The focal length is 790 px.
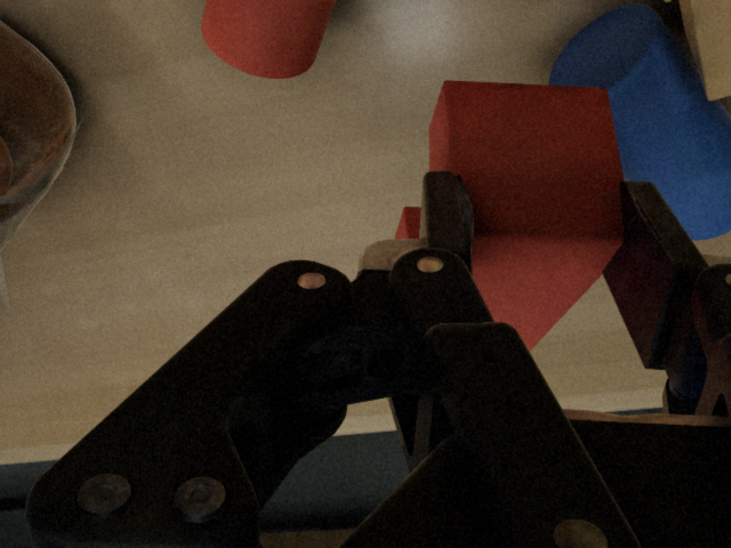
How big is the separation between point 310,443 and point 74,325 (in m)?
0.31

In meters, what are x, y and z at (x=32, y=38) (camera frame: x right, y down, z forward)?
(-0.117, -0.083, 0.278)

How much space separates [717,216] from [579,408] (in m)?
0.18

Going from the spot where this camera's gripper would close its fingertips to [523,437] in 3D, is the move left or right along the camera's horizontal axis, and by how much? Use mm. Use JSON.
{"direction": "left", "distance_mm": 18}

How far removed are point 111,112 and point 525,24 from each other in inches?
6.13

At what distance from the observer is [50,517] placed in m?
0.08

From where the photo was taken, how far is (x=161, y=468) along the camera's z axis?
8.5 cm

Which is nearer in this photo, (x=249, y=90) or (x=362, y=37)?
(x=362, y=37)

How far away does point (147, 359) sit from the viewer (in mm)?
420

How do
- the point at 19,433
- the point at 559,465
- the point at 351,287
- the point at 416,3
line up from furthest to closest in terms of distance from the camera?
the point at 19,433
the point at 416,3
the point at 351,287
the point at 559,465

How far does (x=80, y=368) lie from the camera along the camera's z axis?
0.43 m

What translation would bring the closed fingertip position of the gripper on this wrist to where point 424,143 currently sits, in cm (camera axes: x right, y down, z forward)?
(-1.3, -3.6, 12.9)

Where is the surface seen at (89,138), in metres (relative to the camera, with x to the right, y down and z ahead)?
(-0.108, -0.053, 0.310)

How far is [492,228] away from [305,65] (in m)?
0.11

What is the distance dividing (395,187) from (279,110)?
0.06 meters

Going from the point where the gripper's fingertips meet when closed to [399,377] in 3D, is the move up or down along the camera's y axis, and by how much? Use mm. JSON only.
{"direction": "down", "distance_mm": 29}

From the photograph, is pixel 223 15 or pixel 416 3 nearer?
pixel 223 15

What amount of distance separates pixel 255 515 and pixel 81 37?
239 millimetres

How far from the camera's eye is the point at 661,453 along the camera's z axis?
93 millimetres

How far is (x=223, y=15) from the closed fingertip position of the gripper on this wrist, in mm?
114

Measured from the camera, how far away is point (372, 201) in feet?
1.05

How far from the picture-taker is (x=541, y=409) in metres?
0.09

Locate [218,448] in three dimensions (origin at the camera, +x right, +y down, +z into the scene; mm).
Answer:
(-16, 19, 88)

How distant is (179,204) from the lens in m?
0.33

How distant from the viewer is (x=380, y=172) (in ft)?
1.02

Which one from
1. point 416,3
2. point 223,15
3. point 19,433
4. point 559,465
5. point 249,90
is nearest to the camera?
point 559,465

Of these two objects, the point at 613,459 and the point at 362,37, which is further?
the point at 362,37
